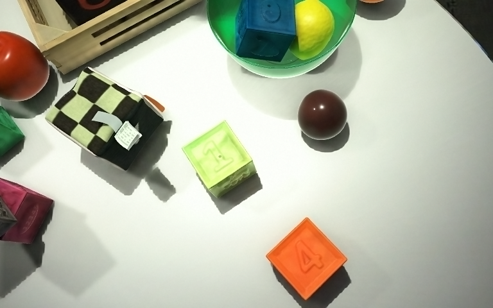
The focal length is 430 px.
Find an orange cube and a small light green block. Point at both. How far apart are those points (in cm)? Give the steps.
Orange cube: at (291, 256), depth ≈ 40.2 cm
Small light green block: at (213, 155), depth ≈ 43.6 cm
Gap across the image ≈ 12.1 cm
Depth gap = 43.6 - 40.2 = 3.4 cm
Total distance = √(gap across the image² + depth gap²) = √(12.1² + 3.4²) = 12.6 cm
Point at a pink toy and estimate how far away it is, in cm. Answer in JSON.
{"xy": [27, 213], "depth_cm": 45.9}
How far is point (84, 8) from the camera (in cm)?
51.6
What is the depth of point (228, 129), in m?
0.440
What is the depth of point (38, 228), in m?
0.486
